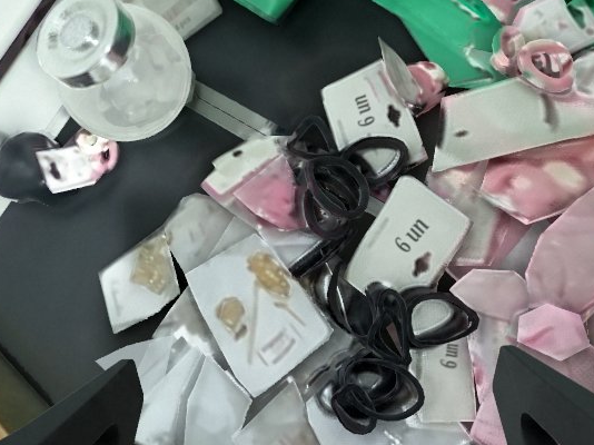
Prompt: In your own frame, how far and which ways do you need to move to touch the flat plastic packet @ (x=278, y=425)? (Unit: inches) Return JSON. Positive means right and up and forward.
Response: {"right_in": -0.5, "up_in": -4.4, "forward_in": 2.9}

Prompt: How far should I advance the hand so its fingertips are level with the white jewelry packet @ (x=265, y=344)? (Unit: inches) Return JSON.
Response: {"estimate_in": 4.1}

Prompt: In the wrist view, how should the gripper be shifted to sit in line with the large gold box @ (x=12, y=402)? (Unit: inches) Return JSON. Use signs: + is right and up.
Response: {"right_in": -7.4, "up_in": -5.9}

Prompt: From the gripper's perspective, how far above or below its aim is the clear round jar @ (x=167, y=70)? (Unit: inches) Return JSON. Positive means up.
Response: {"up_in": 1.5}

Prompt: Is the hair tie card @ (x=414, y=248) less than 3 inches from where the fingers end? Return JSON.
Response: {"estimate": false}

Prompt: In the approach direction, what's the distance between the fingertips and the large gold box @ (x=12, y=402)? (Unit: inches) Return JSON.
Response: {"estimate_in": 4.6}

Prompt: I need the approach-axis distance from the fingertips to the clear round jar @ (x=167, y=70). (Unit: inches) Return JSON.
Response: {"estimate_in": 8.6}

